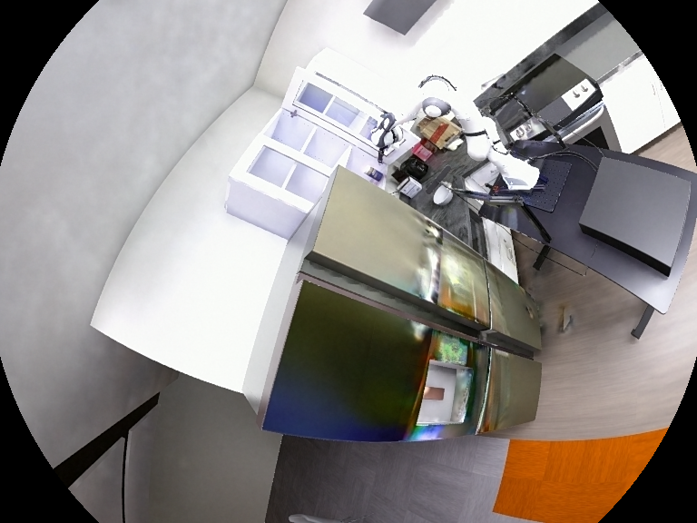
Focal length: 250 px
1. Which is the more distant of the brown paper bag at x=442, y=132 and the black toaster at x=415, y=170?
Farther: the black toaster
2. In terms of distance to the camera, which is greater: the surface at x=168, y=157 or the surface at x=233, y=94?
The surface at x=233, y=94 is more distant.
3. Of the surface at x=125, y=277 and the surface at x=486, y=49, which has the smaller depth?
The surface at x=125, y=277 is nearer.
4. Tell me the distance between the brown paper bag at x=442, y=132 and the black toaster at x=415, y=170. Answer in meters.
About 0.44 m.
